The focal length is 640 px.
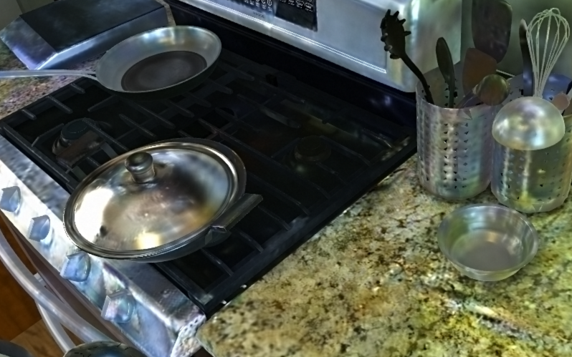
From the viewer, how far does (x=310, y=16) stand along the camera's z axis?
1142 mm

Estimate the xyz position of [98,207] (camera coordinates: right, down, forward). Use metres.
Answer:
(-0.271, 0.043, 0.929)

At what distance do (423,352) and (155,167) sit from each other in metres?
0.471

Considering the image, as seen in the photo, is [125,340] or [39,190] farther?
[39,190]

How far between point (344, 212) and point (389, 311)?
213mm

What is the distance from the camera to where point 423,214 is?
100.0cm

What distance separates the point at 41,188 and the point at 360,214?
589mm

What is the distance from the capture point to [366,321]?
0.862 metres

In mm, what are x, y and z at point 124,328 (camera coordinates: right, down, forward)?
(-242, 225, 956)

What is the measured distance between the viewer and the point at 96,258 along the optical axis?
101.8cm

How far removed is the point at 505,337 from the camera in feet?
2.653

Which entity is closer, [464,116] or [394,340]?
[394,340]

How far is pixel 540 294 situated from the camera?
2.788 feet

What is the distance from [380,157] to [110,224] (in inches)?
18.13

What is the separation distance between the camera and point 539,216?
3.140 ft

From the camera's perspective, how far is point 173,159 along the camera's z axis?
97.9cm

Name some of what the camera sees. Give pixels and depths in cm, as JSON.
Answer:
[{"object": "silver pan lid", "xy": [170, 207], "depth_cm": 90.6}, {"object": "metal ladle", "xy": [529, 114], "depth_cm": 77.0}, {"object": "small bowl", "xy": [507, 240], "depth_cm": 91.6}, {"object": "grate", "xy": [324, 205], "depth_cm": 101.3}]
